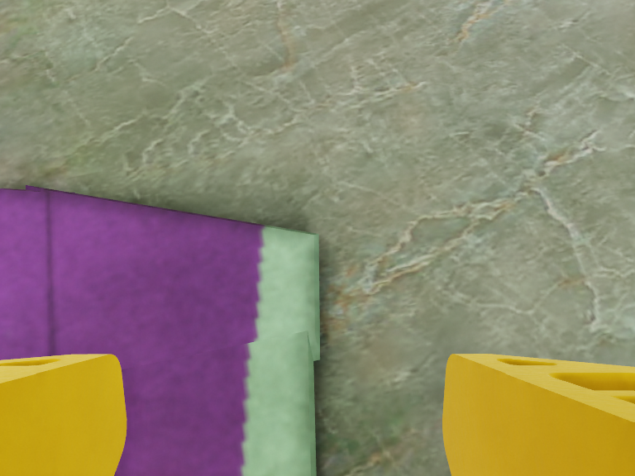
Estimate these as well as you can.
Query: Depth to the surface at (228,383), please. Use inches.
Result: approximately 4.9 in
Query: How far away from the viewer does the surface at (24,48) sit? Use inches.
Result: approximately 6.3 in
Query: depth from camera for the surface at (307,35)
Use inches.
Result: approximately 6.4 in
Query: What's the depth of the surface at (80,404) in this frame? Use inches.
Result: approximately 2.6 in
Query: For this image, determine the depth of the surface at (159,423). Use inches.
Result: approximately 4.7 in
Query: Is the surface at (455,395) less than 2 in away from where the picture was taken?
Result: no
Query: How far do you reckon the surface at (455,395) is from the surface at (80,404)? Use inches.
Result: approximately 1.9 in
